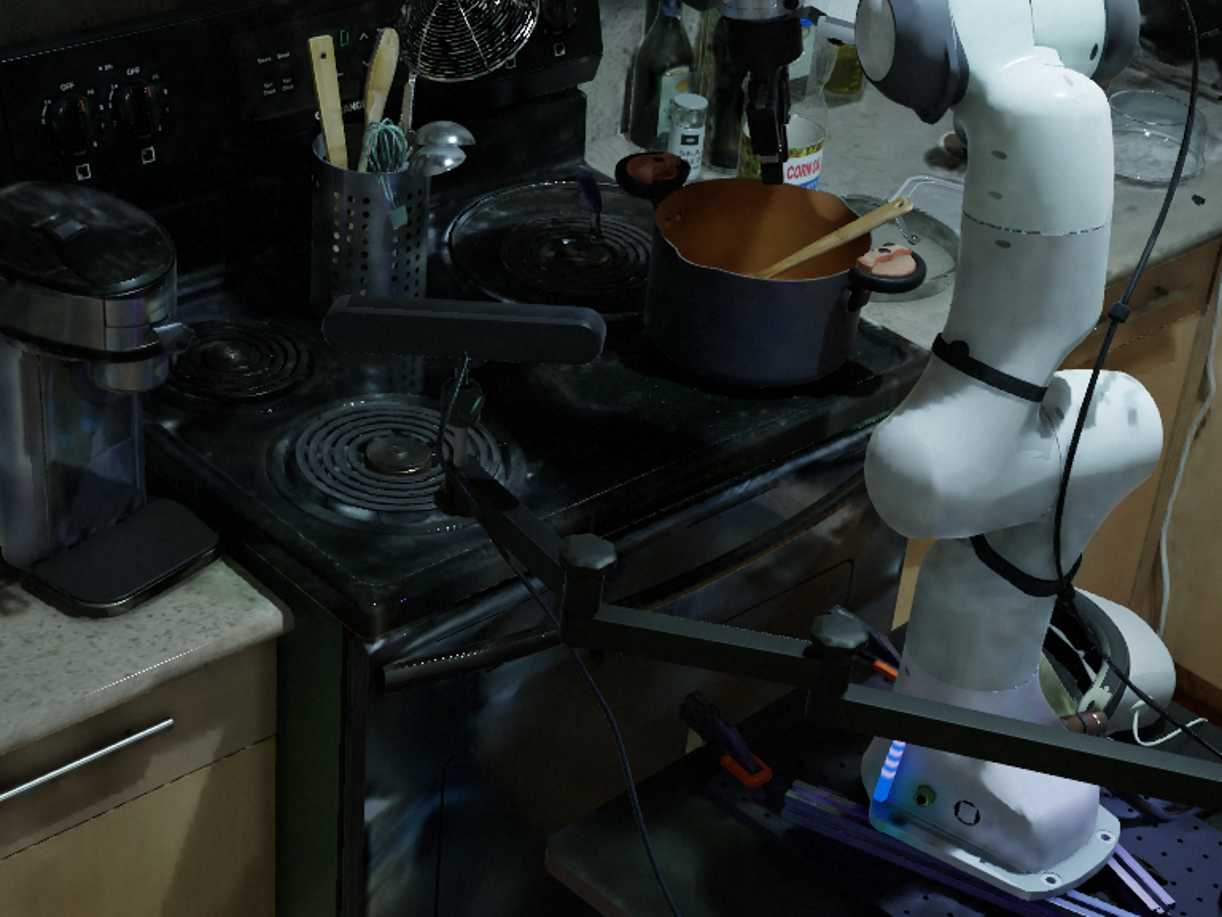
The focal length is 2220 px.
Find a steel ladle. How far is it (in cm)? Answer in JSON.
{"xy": [455, 136], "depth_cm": 218.6}
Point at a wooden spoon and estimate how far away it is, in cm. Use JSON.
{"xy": [869, 225], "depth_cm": 226.5}
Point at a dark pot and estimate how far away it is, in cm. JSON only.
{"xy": [716, 255], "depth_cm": 238.8}
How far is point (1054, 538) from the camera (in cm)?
172.0
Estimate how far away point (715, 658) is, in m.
1.325
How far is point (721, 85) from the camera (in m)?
2.751
